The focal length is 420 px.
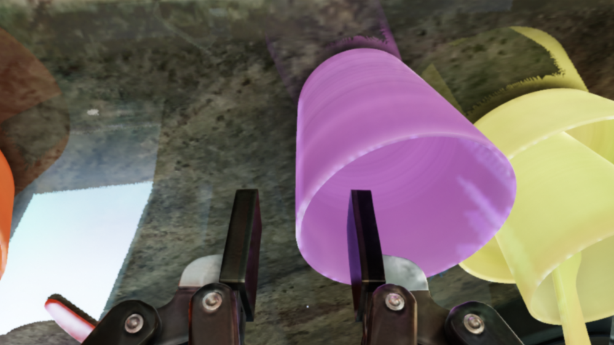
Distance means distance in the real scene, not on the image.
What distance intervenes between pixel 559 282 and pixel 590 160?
62mm

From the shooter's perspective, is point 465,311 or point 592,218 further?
point 592,218

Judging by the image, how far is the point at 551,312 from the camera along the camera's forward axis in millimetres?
212

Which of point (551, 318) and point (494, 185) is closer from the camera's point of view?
point (494, 185)

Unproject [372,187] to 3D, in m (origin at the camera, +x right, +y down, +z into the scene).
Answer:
(0.032, 0.007, 0.204)

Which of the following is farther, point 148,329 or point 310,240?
point 310,240

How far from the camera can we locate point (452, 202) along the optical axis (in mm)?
176

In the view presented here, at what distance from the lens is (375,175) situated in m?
0.208

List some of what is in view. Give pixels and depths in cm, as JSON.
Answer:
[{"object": "red knife", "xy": [78, 324], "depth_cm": 29.5}]

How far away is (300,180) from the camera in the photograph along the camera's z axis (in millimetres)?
145

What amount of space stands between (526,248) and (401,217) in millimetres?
58

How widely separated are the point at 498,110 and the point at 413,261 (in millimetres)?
96

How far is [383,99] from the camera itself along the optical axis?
14.0 centimetres

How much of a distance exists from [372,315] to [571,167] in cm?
14.5

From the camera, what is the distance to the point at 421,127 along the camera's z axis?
122mm

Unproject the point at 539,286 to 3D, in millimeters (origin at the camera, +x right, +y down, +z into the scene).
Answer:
(123, 61, 222)

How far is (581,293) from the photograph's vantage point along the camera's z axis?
221mm

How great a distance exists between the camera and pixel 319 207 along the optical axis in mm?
181
